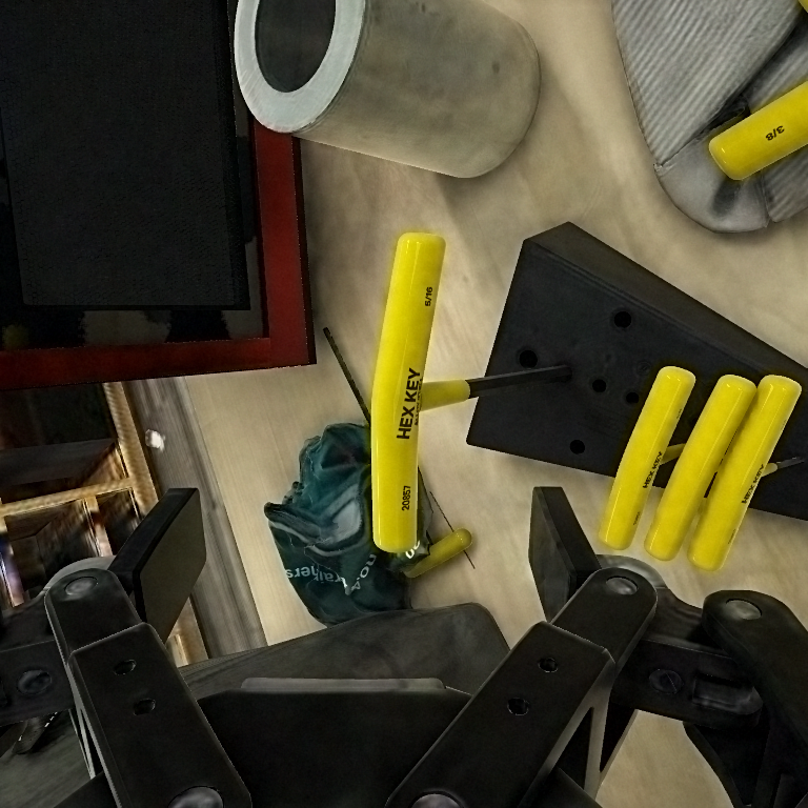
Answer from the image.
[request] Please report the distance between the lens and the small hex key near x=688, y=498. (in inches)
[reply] ~9.4 in
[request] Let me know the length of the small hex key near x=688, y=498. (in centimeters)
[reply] ~7.8 cm
